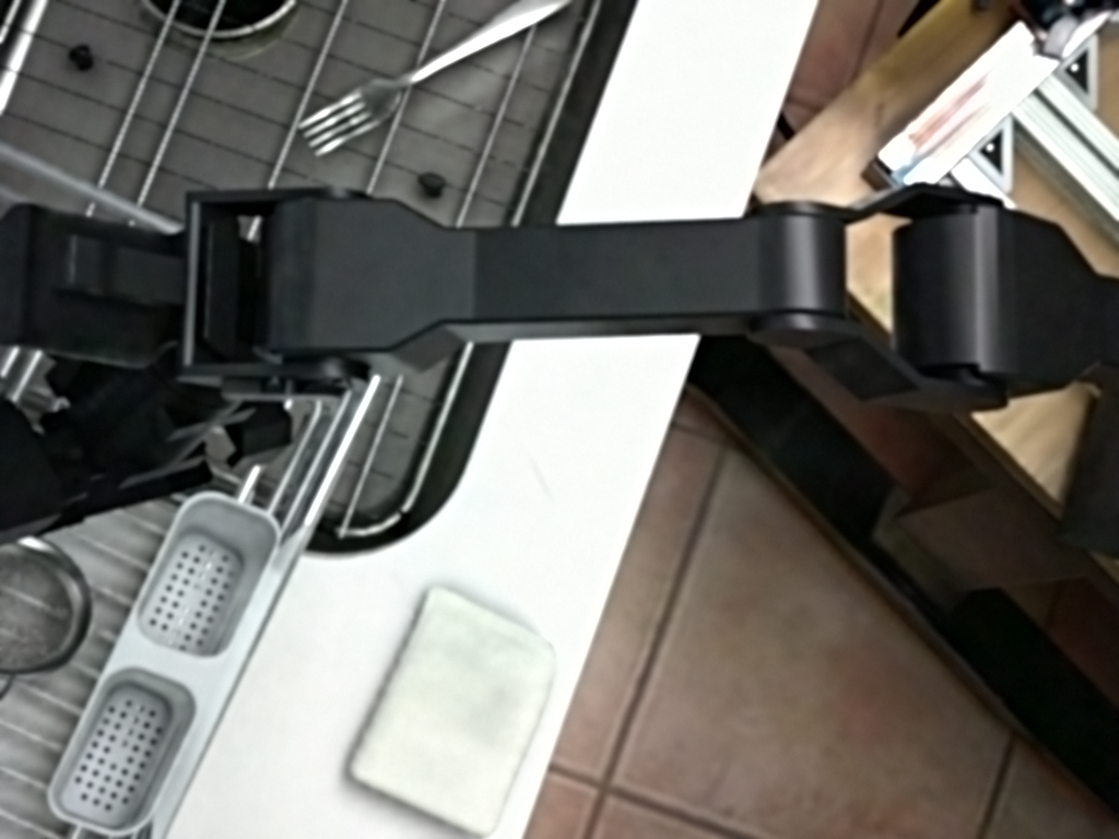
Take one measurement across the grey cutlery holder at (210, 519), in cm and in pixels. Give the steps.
Actual span ~ 5.4 cm
Edges: (119, 640), (229, 691)
Apparent span = sqrt((229 - 119)**2 + (691 - 640)**2) = 121 px
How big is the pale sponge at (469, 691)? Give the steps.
Actual span ~ 10.4 cm
Edges: (416, 808), (504, 617)
Apparent span = sqrt((504 - 416)**2 + (808 - 617)**2) = 210 px
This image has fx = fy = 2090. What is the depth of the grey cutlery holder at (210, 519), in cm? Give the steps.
Distance from the camera = focal length * actual span / apparent span = 2090 * 5.4 / 121 = 93.3 cm
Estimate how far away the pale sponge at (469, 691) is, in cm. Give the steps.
Distance from the camera = focal length * actual span / apparent span = 2090 * 10.4 / 210 = 103.5 cm
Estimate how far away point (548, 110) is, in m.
1.353
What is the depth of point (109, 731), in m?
1.009
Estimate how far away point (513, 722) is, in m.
1.022
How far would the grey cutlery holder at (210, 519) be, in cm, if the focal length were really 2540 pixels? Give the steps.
Distance from the camera = focal length * actual span / apparent span = 2540 * 5.4 / 121 = 113.4 cm
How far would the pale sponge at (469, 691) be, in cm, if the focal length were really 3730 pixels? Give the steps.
Distance from the camera = focal length * actual span / apparent span = 3730 * 10.4 / 210 = 184.7 cm
